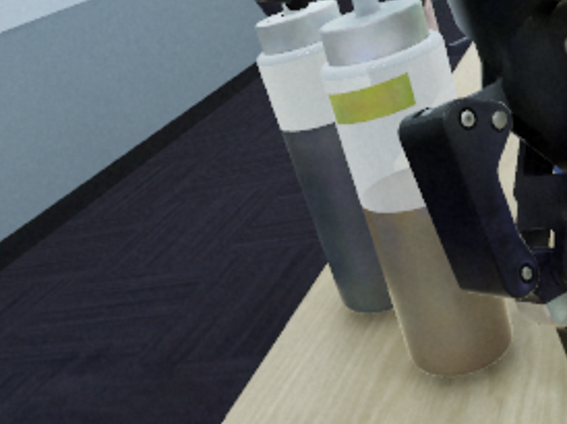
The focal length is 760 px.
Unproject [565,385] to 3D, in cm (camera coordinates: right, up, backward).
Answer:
(11.4, -7.0, -28.9)

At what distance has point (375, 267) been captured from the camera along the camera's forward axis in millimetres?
379

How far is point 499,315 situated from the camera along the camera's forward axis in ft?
1.025

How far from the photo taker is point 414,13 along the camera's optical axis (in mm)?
273

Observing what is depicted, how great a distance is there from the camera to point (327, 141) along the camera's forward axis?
1.168 feet

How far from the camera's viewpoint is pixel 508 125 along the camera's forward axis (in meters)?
0.209

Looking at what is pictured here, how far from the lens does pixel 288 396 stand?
0.352 metres

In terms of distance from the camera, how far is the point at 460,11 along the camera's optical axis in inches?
9.18

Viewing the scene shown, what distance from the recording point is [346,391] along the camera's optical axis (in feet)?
1.111

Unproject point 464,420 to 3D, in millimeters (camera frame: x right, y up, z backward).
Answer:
(73, -84, -292)

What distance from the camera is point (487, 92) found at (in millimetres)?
218
